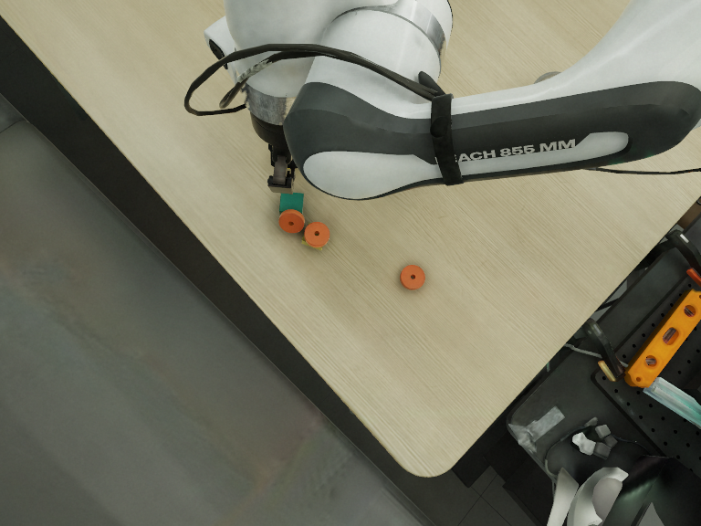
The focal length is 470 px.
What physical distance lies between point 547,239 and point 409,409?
1.118 feet

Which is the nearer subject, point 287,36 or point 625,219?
point 287,36

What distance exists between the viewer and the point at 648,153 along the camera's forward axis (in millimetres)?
275

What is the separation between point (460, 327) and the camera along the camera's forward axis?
69.2 centimetres

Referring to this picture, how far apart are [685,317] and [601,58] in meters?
0.665

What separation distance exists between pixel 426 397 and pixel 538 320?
0.682 ft

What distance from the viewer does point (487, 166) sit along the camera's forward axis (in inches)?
12.00

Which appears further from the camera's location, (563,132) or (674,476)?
(674,476)

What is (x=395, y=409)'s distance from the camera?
655 mm

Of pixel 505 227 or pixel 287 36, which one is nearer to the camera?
pixel 287 36

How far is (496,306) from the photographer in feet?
2.314

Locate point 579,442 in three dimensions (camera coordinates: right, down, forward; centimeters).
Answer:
(33.5, 26.2, 69.1)

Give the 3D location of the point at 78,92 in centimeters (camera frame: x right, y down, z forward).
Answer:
(-42.0, -26.4, 73.1)

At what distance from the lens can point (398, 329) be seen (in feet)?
2.242

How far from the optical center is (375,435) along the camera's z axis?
0.644 metres

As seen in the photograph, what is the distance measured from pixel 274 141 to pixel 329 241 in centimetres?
23.5

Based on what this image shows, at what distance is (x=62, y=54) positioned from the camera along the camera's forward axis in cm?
74.5
